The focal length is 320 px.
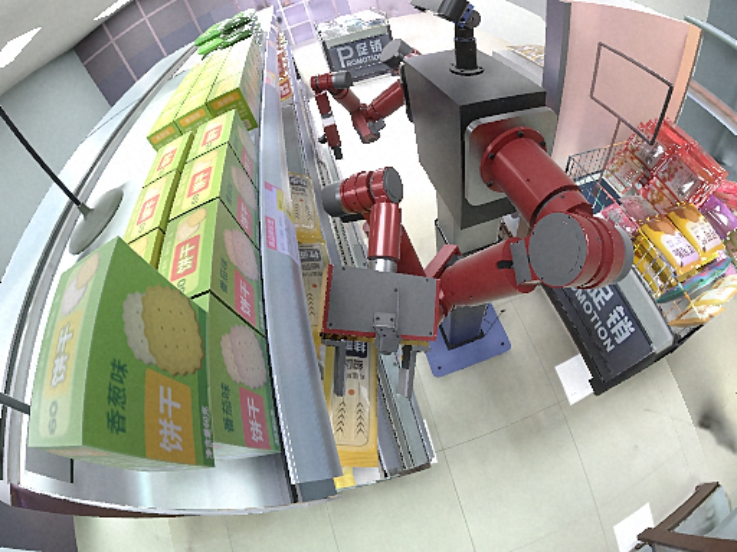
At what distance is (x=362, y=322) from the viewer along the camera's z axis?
38.0 centimetres

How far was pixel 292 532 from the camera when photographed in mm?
1174

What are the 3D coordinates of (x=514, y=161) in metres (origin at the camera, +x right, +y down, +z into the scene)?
(0.234, -0.184, 0.455)

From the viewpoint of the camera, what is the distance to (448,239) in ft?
3.019

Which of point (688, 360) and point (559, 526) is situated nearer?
point (559, 526)

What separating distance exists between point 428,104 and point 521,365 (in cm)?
130.7

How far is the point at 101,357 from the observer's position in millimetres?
68

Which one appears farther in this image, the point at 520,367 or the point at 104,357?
the point at 520,367

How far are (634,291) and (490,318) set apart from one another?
2.573 ft

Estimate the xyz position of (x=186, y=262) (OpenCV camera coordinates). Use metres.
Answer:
(-0.104, -0.008, 0.162)

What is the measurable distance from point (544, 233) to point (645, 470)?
161.2 cm

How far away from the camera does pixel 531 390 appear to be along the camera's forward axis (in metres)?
1.333

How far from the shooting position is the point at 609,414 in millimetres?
1150

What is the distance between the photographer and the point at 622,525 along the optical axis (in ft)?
2.714

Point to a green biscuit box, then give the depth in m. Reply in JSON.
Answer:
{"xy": [218, 170], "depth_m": 0.209}

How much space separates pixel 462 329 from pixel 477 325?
0.074 m

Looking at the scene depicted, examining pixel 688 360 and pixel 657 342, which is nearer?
pixel 657 342

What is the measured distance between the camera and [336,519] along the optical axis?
3.901 ft
